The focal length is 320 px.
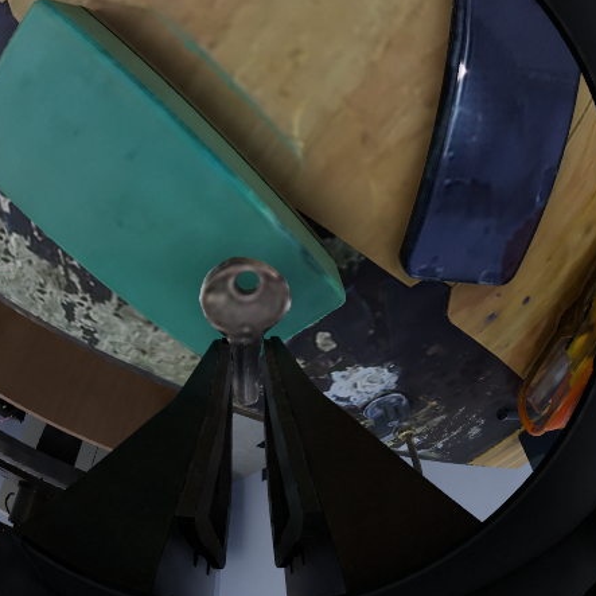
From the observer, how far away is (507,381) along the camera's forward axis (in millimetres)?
251

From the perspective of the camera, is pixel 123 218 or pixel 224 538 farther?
pixel 123 218

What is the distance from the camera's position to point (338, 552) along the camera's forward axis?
0.097ft

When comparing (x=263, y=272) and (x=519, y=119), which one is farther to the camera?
(x=519, y=119)

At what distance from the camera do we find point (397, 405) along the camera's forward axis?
8.76 inches

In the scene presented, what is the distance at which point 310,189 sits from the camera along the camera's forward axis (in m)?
0.12

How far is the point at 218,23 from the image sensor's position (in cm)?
8.1

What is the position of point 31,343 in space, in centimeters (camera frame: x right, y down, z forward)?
(-33.5, 6.9, 31.0)

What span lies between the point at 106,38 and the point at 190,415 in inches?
4.22

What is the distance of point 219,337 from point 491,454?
460 mm

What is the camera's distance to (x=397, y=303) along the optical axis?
17.1 centimetres

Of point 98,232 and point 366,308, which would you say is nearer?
point 98,232

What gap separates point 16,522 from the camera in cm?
20.0

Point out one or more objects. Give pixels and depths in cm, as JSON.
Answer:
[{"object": "silver lock cylinder", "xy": [402, 425], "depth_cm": 20.9}, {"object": "green box", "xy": [70, 88], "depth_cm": 6.0}, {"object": "small silver key", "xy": [224, 304], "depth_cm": 8.3}]

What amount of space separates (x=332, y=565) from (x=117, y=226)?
4.07 inches

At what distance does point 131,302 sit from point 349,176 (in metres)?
0.10

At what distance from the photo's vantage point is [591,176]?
133 millimetres

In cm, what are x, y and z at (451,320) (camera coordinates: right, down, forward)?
(9.4, 1.5, 18.4)
